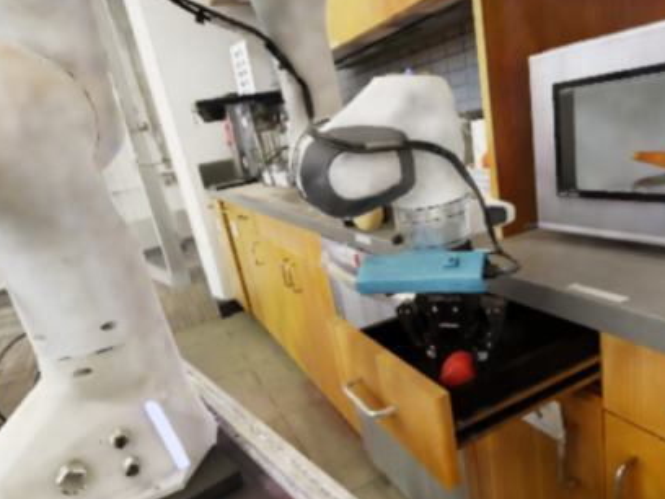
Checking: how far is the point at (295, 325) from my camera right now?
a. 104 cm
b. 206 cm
b. 206 cm
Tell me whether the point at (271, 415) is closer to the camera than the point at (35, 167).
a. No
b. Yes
a. No
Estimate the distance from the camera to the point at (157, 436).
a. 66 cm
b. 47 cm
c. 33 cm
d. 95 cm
b. 47 cm
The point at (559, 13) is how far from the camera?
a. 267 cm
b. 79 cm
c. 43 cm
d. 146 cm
b. 79 cm
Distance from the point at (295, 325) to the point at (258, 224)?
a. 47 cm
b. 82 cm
a. 47 cm
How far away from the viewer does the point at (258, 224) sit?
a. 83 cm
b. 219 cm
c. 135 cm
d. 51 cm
b. 219 cm
